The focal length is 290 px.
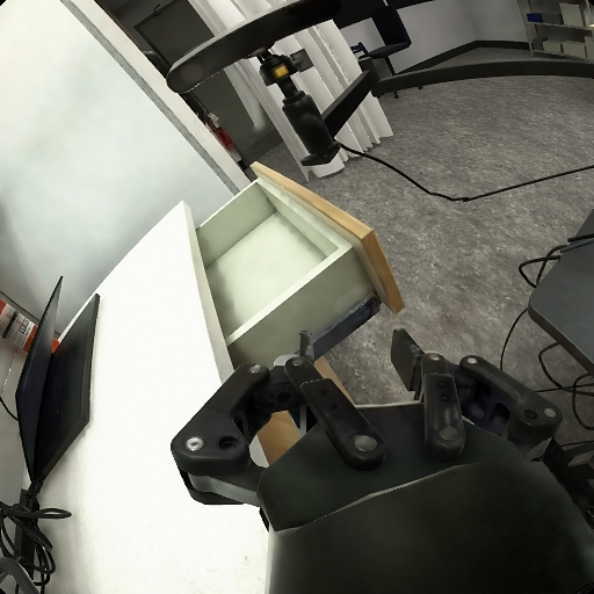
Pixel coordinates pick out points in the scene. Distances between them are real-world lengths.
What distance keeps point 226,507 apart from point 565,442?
1026 mm

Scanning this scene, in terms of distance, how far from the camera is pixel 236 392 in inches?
3.92

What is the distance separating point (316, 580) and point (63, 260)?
854 mm

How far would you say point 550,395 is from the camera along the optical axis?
2.127 ft

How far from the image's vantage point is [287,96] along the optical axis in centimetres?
22.0

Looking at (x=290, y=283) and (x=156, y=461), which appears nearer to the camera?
(x=156, y=461)

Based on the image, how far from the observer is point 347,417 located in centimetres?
8.0

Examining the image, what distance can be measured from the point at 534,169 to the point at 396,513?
191.9 centimetres

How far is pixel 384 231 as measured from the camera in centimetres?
148.3

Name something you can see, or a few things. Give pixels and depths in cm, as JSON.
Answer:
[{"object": "white panel", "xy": [150, 78], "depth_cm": 45.5}, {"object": "black laptop", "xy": [49, 401], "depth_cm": 37.5}]

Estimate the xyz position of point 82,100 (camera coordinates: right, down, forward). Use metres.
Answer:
(-0.484, -0.445, 0.409)

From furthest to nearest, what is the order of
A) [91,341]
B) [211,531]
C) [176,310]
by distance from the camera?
[91,341] > [176,310] > [211,531]

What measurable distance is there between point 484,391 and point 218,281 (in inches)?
22.65

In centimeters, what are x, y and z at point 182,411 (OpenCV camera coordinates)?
(-9.5, 9.5, 21.3)

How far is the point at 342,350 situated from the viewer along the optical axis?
119.9 centimetres

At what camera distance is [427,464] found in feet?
0.213

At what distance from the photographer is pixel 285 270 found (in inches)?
20.28

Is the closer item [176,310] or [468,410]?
[468,410]
